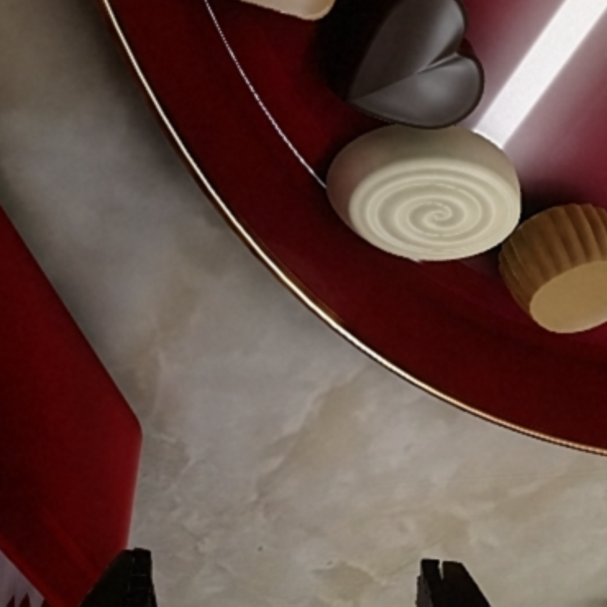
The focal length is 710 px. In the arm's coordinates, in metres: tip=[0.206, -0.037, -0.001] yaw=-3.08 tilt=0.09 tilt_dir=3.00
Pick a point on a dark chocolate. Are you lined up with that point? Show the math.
Dark chocolate: at (378, 64)
Going straight down, the gripper lands at: (263, 278)
Offset right in the picture ~ 0.019 m
Offset up in the picture ~ 0.053 m
Picture right, in the arm's axes = (cos(yaw), sin(yaw)) = (cos(-3.08), sin(-3.08)) = (-0.998, -0.062)
Picture up, in the arm's axes = (-sin(yaw), cos(yaw)) = (0.062, -0.998)
Move = offset right * picture right + offset up * picture up = 0.019 * (-0.998, -0.062) + 0.053 * (0.062, -0.998) = (-0.016, -0.054) m
Target = tip + move = (0.206, -0.037) + (-0.016, -0.054) = (0.190, -0.091) m
Length of the move = sqrt((-0.016)**2 + (-0.054)**2) = 0.056 m
Lined up (within 0.02 m)? 0.056 >= 0.02, so no
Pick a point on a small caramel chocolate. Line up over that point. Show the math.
Small caramel chocolate: at (550, 260)
Going straight down, the gripper lands at: (263, 278)
Offset right in the picture ~ 0.055 m
Offset up in the picture ~ 0.016 m
Picture right, in the arm's axes = (cos(yaw), sin(yaw)) = (cos(-3.08), sin(-3.08)) = (-0.998, -0.062)
Picture up, in the arm's axes = (-sin(yaw), cos(yaw)) = (0.062, -0.998)
Move = offset right * picture right + offset up * picture up = 0.055 * (-0.998, -0.062) + 0.016 * (0.062, -0.998) = (-0.054, -0.019) m
Target = tip + move = (0.206, -0.037) + (-0.054, -0.019) = (0.152, -0.056) m
Length of the move = sqrt((-0.054)**2 + (-0.019)**2) = 0.057 m
Lined up before the move (within 0.02 m)? 0.057 >= 0.02, so no
